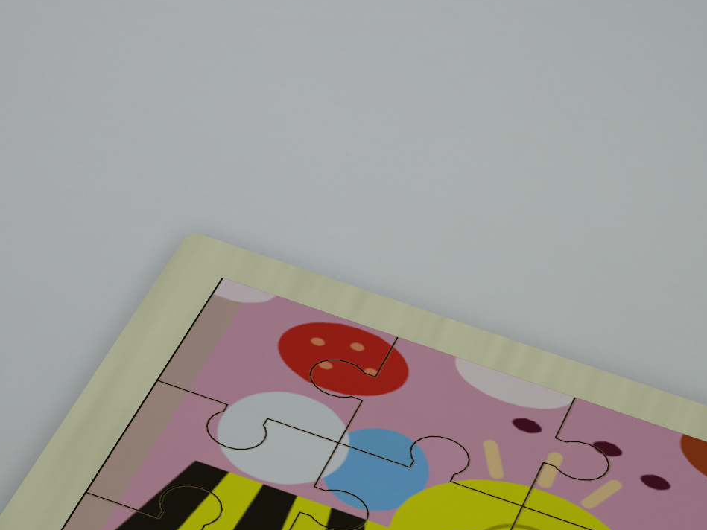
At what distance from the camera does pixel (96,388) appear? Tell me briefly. Looks like 594 millimeters.
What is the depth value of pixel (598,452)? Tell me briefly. 602 millimeters.
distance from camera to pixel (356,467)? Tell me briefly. Somewhere near 589 millimeters.
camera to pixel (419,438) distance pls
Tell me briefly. I'd estimate 597 millimeters.
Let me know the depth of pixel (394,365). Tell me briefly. Somewhere near 610 millimeters.
